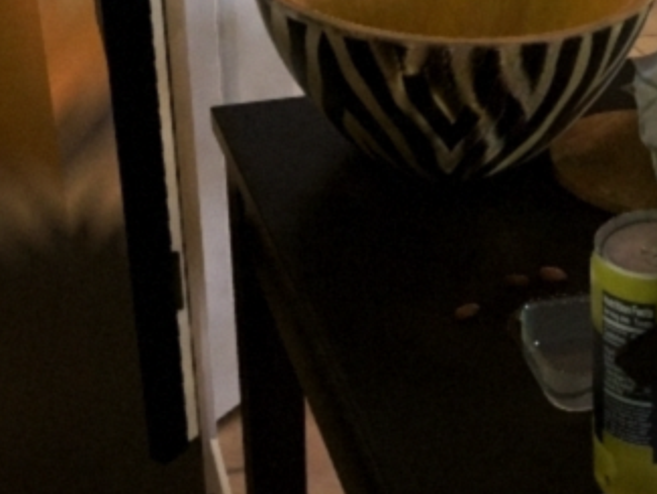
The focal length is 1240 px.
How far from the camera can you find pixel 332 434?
2.797ft

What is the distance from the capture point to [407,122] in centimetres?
88.4

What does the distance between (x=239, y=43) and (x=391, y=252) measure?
81.7cm

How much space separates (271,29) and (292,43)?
1.19 inches

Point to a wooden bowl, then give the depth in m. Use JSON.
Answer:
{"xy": [488, 45], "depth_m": 0.822}

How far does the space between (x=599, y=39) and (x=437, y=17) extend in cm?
26.2

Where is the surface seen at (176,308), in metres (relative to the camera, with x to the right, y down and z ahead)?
(-0.205, 0.084, 1.698)

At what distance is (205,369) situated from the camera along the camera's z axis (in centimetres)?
164.1

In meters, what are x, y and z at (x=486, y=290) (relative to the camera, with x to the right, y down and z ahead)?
(0.108, 0.030, 0.847)

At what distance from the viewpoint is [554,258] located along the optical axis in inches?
34.70

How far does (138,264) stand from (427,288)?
0.847 metres

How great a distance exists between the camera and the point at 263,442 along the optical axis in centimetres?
123.2

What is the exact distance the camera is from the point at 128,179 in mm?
1574

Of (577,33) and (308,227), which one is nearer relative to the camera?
(577,33)

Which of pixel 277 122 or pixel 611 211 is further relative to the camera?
pixel 277 122

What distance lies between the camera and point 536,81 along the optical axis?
85.0 centimetres

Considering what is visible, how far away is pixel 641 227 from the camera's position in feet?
1.851

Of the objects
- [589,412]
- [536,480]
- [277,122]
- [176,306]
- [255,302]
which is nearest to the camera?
[536,480]
